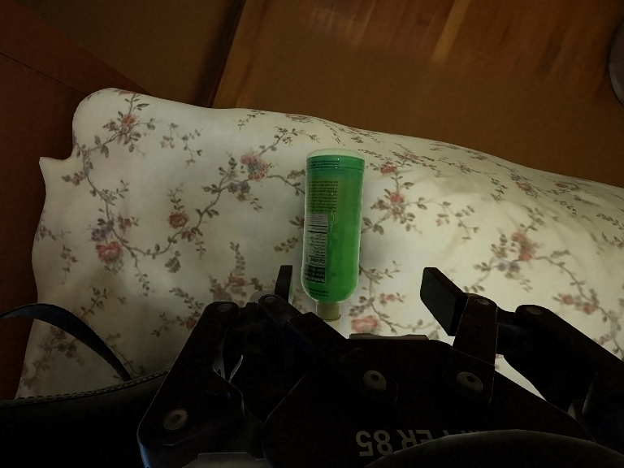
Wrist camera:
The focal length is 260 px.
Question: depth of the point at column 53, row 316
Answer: About 25.2 centimeters.

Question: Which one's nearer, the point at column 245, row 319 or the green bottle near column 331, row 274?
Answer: Closer: the point at column 245, row 319

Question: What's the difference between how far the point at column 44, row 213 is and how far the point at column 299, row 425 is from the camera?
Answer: I'd say 27.8 centimeters.

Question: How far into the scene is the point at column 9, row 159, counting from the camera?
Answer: 30.9 centimeters.

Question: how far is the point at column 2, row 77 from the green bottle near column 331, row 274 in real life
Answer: 40.6 centimeters or so.

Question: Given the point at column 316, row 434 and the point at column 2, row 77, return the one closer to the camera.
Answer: The point at column 316, row 434 is in front.

